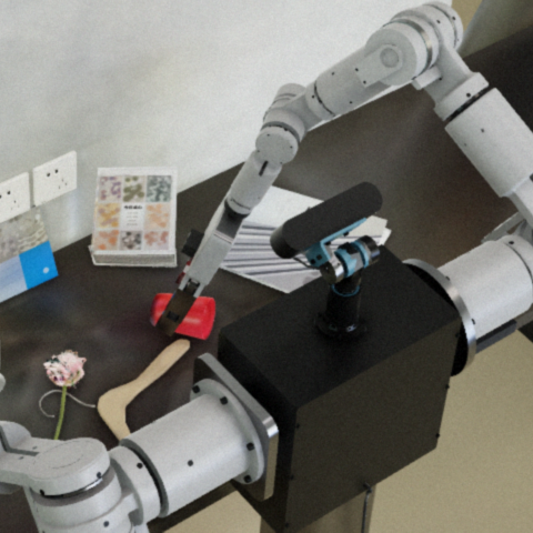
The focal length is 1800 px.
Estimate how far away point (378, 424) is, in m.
2.444
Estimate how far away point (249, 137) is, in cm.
344.9
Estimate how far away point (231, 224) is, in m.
2.908
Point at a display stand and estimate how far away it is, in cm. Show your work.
Pixel: (117, 232)
Endpoints: (93, 216), (176, 217)
Size in the image = sqrt((176 - 93)^2 + (217 - 216)^2) = 83 px
Real size ≈ 14.8 cm
Distance from the camera = focal length * real size / size in the image = 1800 * 14.8 / 83 = 321.0 cm
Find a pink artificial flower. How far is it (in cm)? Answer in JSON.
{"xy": [61, 366], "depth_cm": 303.3}
